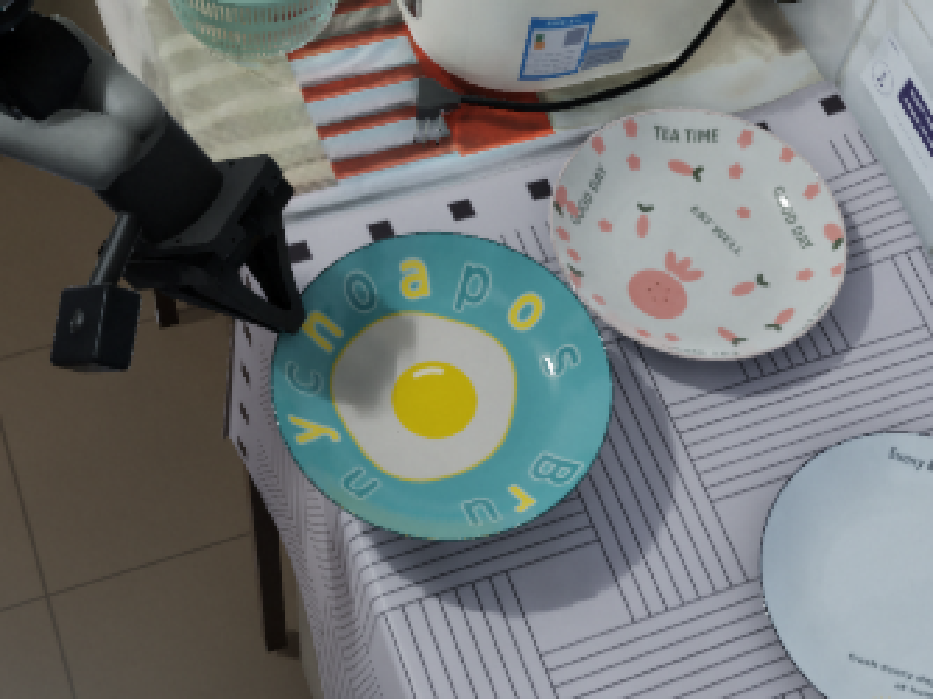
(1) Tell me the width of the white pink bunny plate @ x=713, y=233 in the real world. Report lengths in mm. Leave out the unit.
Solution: 198
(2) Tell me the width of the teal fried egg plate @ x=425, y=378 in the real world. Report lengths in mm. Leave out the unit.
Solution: 197
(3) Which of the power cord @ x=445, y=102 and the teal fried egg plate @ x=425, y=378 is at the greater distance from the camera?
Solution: power cord
